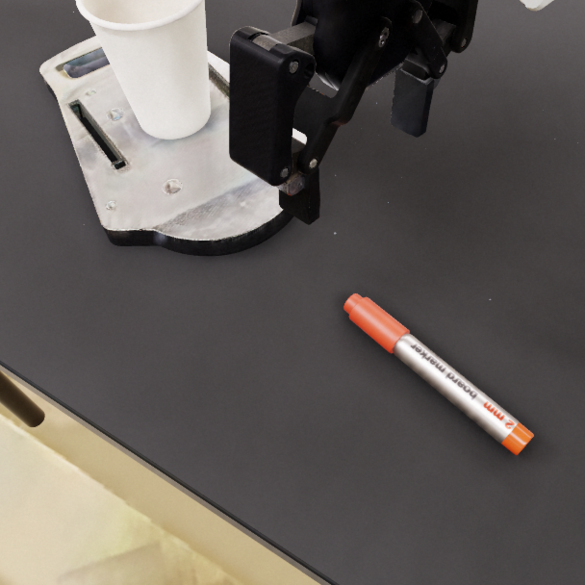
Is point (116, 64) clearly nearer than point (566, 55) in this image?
Yes

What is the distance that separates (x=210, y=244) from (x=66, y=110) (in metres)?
0.19

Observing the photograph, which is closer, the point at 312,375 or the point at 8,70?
the point at 312,375

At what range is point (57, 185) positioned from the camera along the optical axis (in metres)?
0.49

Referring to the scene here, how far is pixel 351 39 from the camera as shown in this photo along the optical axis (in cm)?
24.2

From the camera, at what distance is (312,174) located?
27.9 cm

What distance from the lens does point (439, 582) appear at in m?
0.32

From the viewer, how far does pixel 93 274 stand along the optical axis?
436 mm

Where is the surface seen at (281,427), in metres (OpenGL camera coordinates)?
(-0.007, -0.083, -0.368)

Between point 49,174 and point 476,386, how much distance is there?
14.59 inches

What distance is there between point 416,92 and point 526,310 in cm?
17.2

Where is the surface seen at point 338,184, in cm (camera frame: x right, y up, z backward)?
(3.6, 8.6, -47.5)

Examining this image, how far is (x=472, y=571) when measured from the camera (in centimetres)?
32.0

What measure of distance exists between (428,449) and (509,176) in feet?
0.78

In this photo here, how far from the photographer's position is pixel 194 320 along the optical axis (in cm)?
41.2

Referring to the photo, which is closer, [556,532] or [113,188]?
[556,532]

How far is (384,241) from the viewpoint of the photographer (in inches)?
17.39
